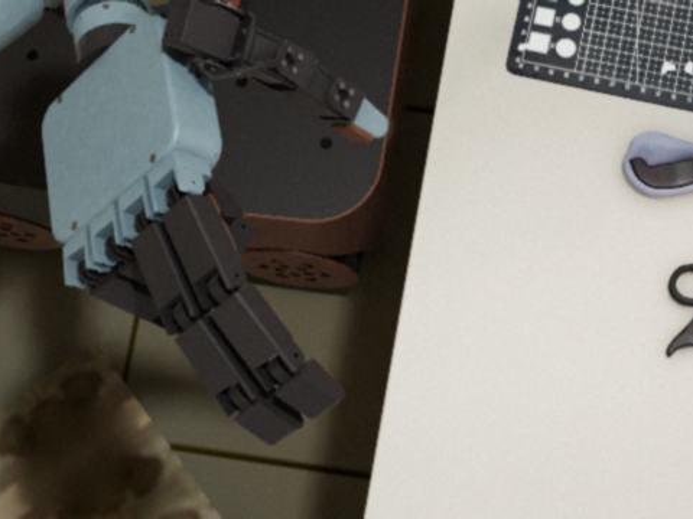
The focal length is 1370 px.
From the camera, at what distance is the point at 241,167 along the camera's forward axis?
136.5 centimetres

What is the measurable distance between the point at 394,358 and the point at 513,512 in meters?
0.118

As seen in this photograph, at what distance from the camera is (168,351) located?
160.9 centimetres

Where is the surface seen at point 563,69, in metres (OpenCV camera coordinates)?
(0.142, -0.124, 0.896)

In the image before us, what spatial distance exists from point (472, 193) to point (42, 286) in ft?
2.892

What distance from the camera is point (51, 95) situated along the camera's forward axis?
1395mm

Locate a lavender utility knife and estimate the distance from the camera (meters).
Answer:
(682,175), 0.860 meters

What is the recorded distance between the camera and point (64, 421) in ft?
5.209

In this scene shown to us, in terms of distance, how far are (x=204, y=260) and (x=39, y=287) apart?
1.041 meters

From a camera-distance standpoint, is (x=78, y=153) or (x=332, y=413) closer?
(x=78, y=153)

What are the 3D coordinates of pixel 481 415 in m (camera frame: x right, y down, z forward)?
(0.083, 0.096, 0.840)

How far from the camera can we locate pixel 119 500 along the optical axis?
1560 millimetres

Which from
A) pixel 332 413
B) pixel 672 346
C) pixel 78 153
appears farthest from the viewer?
pixel 332 413

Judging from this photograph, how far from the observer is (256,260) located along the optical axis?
4.959ft

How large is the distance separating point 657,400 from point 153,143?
14.18 inches

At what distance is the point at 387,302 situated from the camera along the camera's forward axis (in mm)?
1613

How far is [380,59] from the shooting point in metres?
1.390

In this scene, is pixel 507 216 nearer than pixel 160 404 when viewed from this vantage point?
Yes
